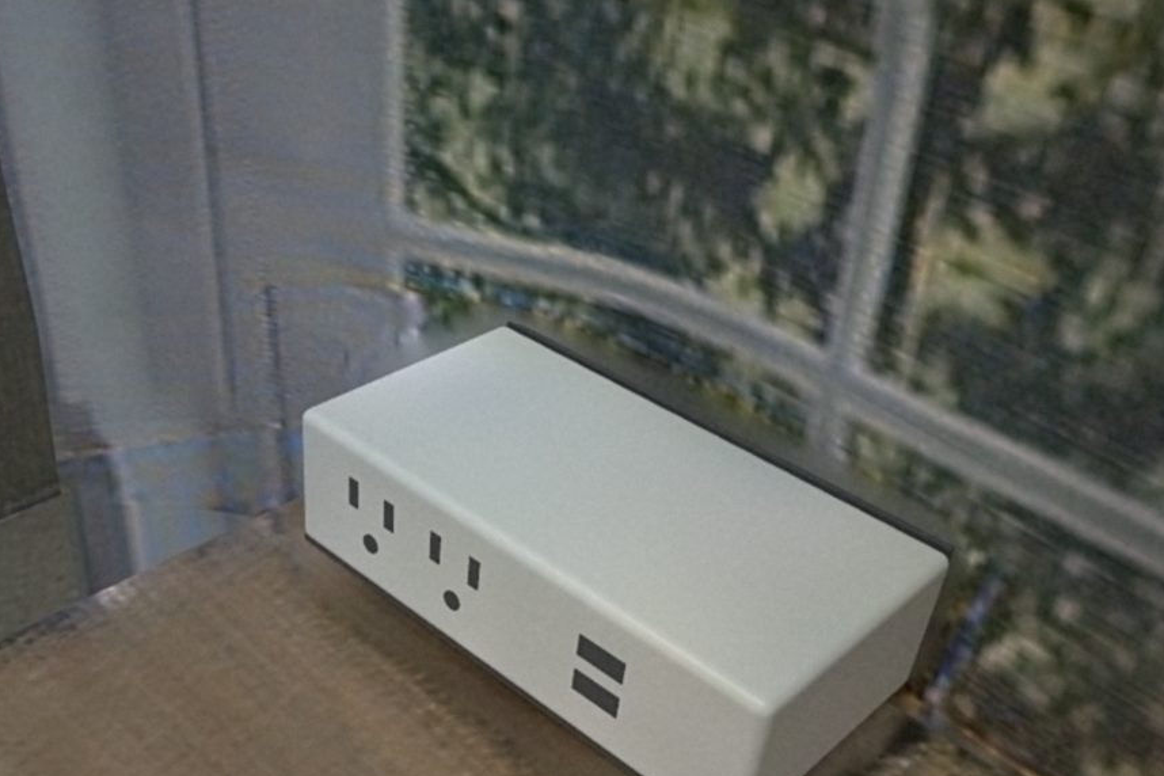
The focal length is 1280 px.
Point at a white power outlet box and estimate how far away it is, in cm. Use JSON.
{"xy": [798, 609], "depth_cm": 26.6}
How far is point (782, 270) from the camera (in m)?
0.298
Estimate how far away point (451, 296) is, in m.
0.365
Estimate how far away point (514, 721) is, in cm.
29.3
